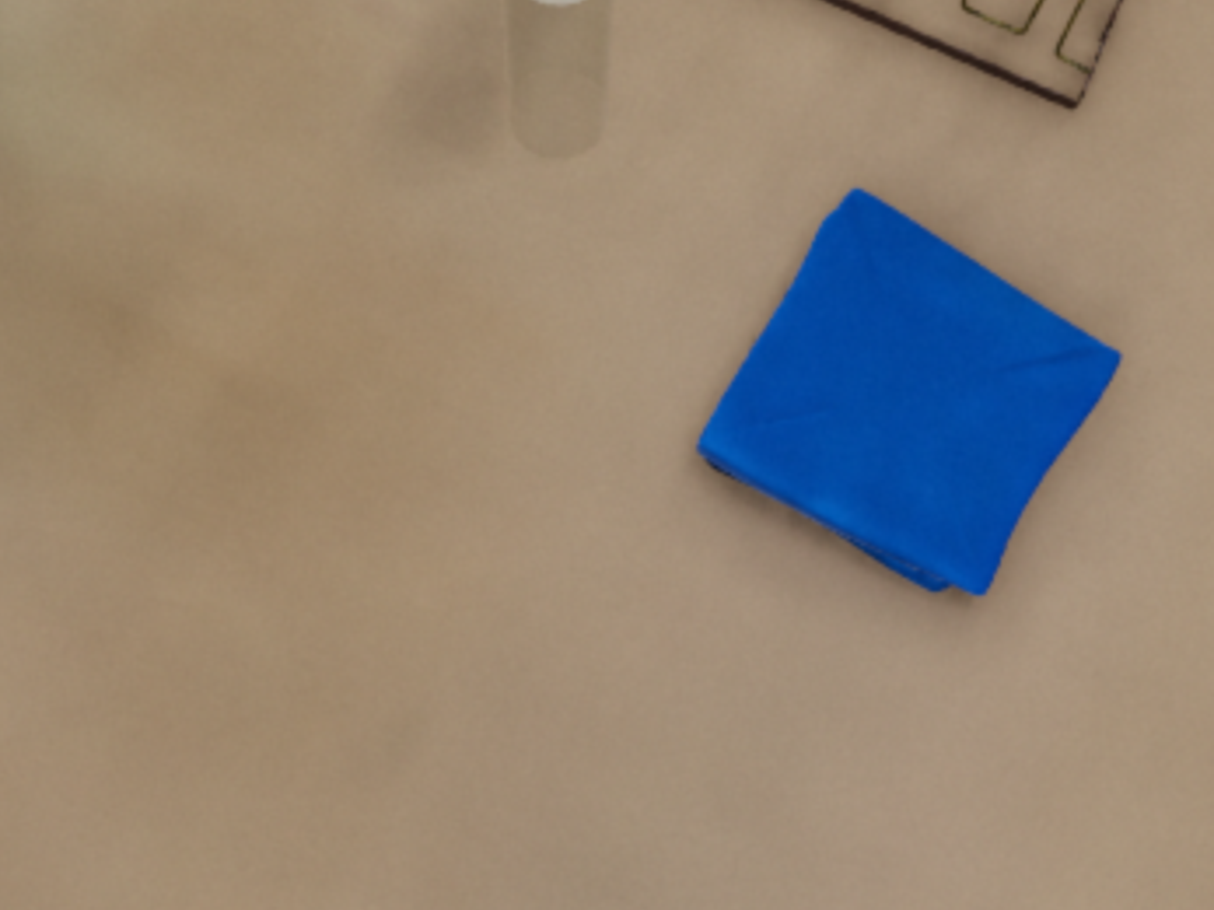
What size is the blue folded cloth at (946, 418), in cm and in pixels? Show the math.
Physical size: about 18.1 cm
Edge pixels: (770, 318), (1045, 475)
Size in pixels = sqrt((1045 - 770)^2 + (475 - 318)^2) = 317 px
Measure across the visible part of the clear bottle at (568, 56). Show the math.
Physical size: about 5.7 cm
Edge pixels: (504, 56), (611, 56)
Size in pixels = 611 - 504 = 107 px
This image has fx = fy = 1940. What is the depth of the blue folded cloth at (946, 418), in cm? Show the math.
Depth = focal length * physical size / size in pixels = 1940 * 18.1 / 317 = 110.8 cm
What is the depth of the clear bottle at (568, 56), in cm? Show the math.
Depth = focal length * physical size / size in pixels = 1940 * 5.7 / 107 = 103.3 cm
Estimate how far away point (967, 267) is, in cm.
114.6
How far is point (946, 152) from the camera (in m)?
1.195
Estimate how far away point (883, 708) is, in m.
1.086
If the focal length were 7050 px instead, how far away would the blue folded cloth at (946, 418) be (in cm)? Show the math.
Depth = focal length * physical size / size in pixels = 7050 * 18.1 / 317 = 402.5 cm
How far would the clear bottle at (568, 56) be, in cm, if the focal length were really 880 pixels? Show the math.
Depth = focal length * physical size / size in pixels = 880 * 5.7 / 107 = 46.9 cm
